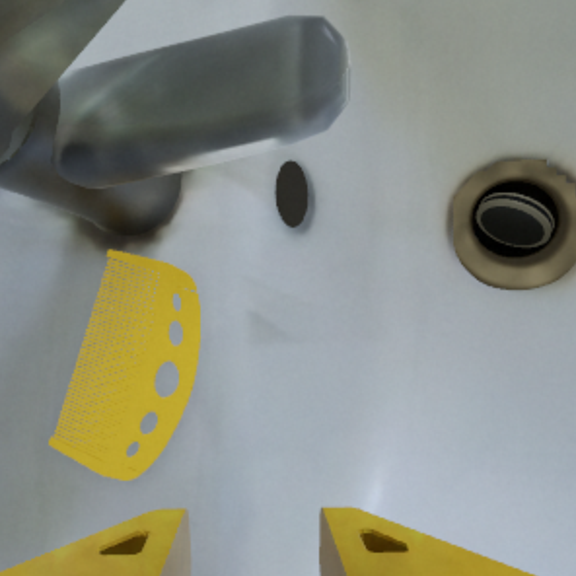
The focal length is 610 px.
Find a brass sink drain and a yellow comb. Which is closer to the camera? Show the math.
Brass sink drain: at (545, 263), depth ≈ 30.7 cm
Yellow comb: at (154, 349), depth ≈ 24.2 cm
Depths: 24.2 < 30.7
Answer: yellow comb
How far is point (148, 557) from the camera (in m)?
0.07
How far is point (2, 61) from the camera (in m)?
0.13
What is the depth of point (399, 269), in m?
0.32
